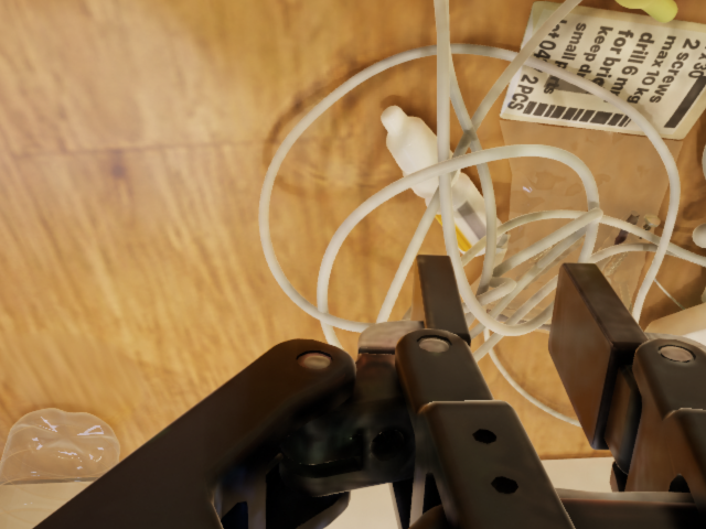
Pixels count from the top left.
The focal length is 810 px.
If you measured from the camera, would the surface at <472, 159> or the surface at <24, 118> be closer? The closer one is the surface at <472, 159>.
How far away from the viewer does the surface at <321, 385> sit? Estimated at 11.4 centimeters.
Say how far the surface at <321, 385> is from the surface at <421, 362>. approx 1.6 centimeters
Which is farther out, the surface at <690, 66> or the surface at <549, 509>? The surface at <690, 66> is deeper.
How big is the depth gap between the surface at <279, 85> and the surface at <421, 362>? 17.6 centimeters.
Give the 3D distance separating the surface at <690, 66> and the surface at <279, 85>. approx 14.6 centimeters
